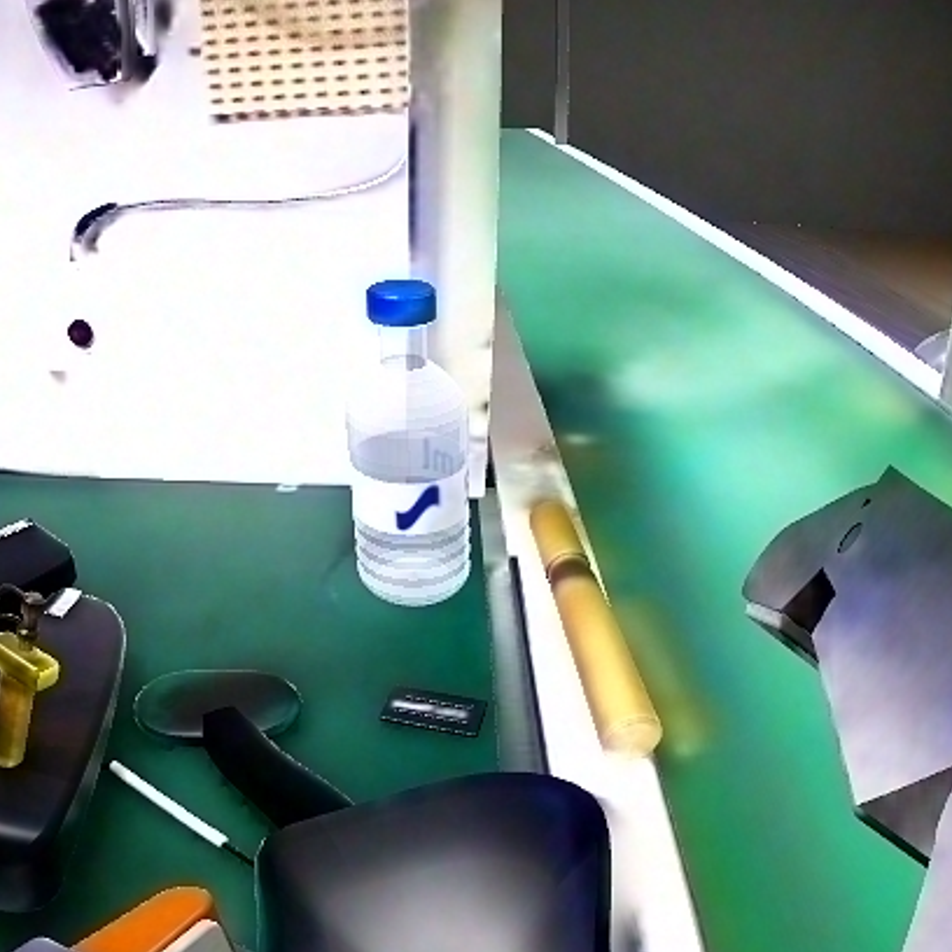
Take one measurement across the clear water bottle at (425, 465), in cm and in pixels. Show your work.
Real size ≈ 6.5 cm
Edge pixels: (350, 465), (469, 465)
Apparent size = 469 − 350 = 119 px
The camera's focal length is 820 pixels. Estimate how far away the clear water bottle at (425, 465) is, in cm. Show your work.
Depth = focal length × real size / apparent size = 820 × 6.5 / 119 = 44.8 cm
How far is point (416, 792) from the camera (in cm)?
29.8
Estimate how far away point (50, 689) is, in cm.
32.4
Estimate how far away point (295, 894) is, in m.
0.262
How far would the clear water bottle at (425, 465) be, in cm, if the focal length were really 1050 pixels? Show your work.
Depth = focal length × real size / apparent size = 1050 × 6.5 / 119 = 57.4 cm
